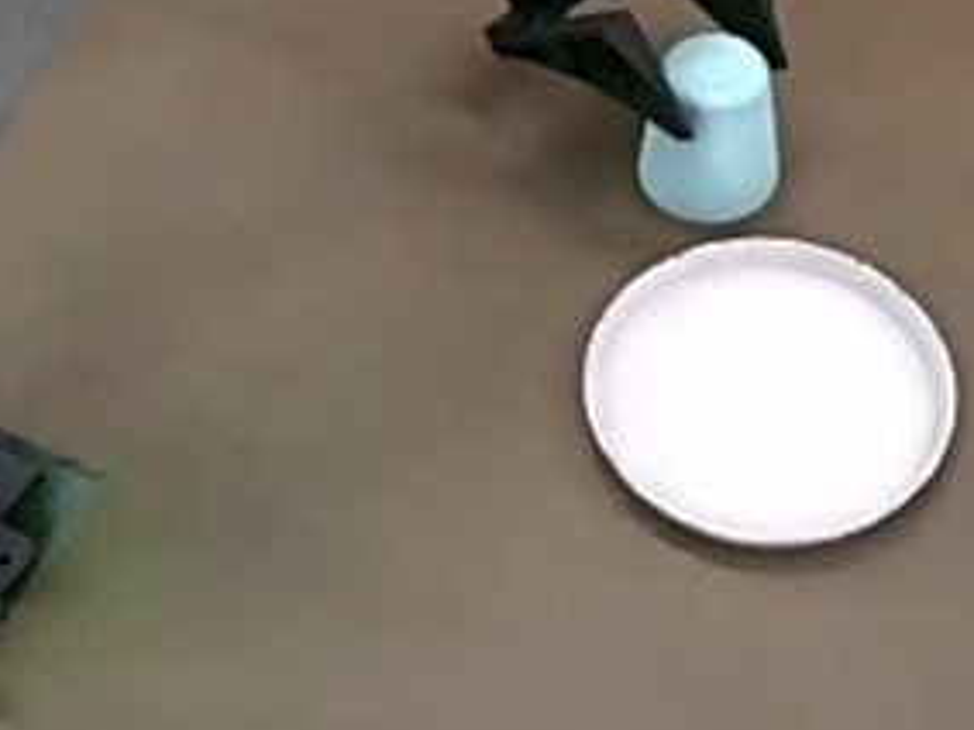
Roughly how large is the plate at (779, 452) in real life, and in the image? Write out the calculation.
Actual span ≈ 18.3 cm
Opposite edges: (585, 394), (952, 394)
Span in the image = 952 - 585 = 367 px
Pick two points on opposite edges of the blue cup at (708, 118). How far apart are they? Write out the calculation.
Actual span ≈ 10.2 cm
Opposite edges: (708, 34), (708, 223)
Span in the image = 223 - 34 = 189 px
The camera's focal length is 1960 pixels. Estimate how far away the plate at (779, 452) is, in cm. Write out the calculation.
Depth = focal length · actual span / span in the image = 1960 · 18.3 / 367 = 97.7 cm
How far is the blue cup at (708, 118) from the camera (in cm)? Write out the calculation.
Depth = focal length · actual span / span in the image = 1960 · 10.2 / 189 = 105.8 cm
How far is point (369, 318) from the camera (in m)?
1.015
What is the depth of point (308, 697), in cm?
87.8
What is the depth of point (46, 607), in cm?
90.4
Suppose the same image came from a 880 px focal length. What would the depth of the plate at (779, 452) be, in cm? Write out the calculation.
Depth = focal length · actual span / span in the image = 880 · 18.3 / 367 = 43.9 cm
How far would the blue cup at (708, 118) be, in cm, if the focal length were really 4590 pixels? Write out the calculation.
Depth = focal length · actual span / span in the image = 4590 · 10.2 / 189 = 247.7 cm
